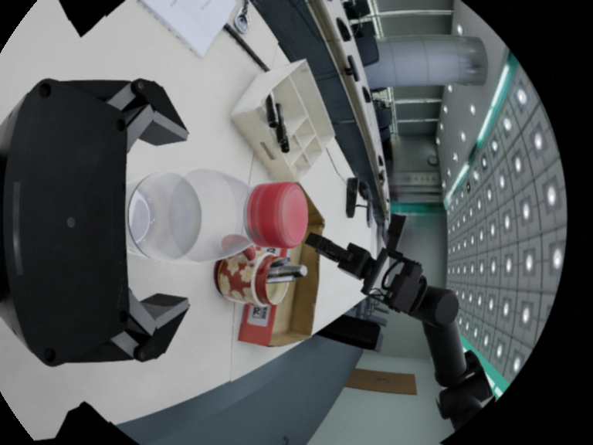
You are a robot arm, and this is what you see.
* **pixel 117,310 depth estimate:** 2.4 inches
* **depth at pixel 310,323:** 22.9 inches
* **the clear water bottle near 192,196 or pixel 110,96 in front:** Pixel 110,96
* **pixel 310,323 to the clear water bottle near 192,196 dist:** 21.9 inches
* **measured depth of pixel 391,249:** 16.7 inches
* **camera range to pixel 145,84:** 3.3 inches
